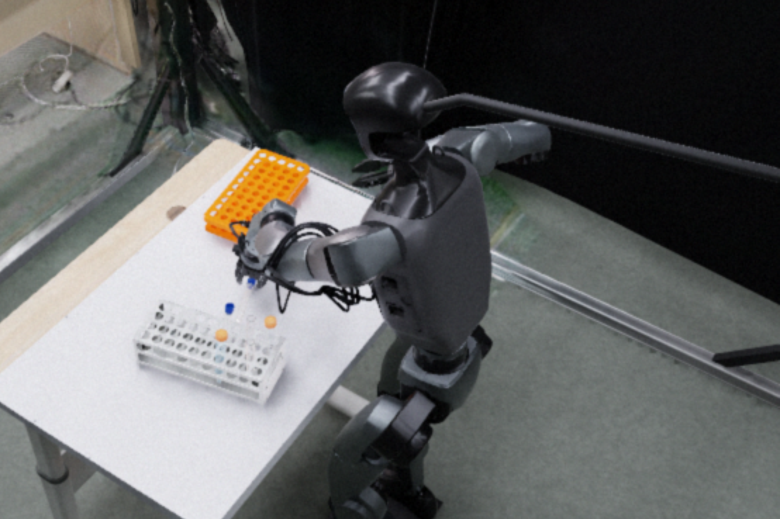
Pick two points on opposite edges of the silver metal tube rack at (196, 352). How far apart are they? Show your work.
Physical span ≈ 25.7 cm
Edge pixels: (139, 327), (280, 374)
Span in the image = √((280 - 139)² + (374 - 327)²) = 149 px
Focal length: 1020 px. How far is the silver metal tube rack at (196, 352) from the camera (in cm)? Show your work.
Distance = focal length × physical span / span in the image = 1020 × 25.7 / 149 = 175.9 cm
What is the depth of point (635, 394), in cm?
261.8
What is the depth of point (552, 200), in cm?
313.5
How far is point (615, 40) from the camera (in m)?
2.484
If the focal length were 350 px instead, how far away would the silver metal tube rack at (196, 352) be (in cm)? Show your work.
Distance = focal length × physical span / span in the image = 350 × 25.7 / 149 = 60.4 cm
